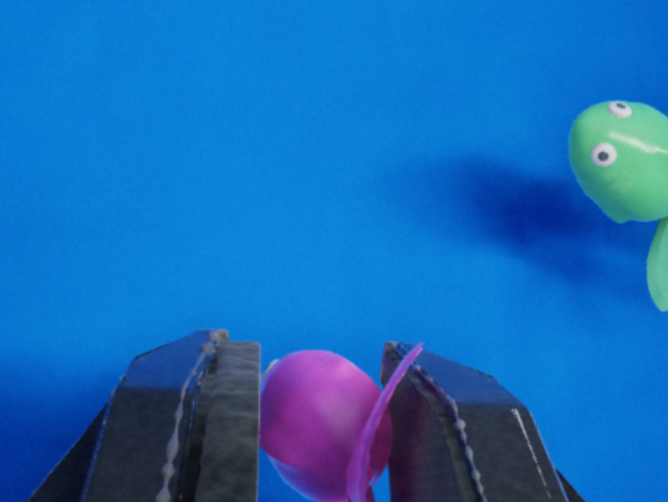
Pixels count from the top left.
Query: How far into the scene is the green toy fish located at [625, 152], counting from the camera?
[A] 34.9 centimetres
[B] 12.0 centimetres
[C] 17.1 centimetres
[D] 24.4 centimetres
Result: [B]
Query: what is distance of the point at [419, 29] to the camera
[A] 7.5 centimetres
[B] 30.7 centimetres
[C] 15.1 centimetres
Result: [C]
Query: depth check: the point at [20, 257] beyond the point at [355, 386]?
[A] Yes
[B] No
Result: [A]
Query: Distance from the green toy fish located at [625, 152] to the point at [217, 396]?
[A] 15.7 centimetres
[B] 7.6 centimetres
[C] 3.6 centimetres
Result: [B]
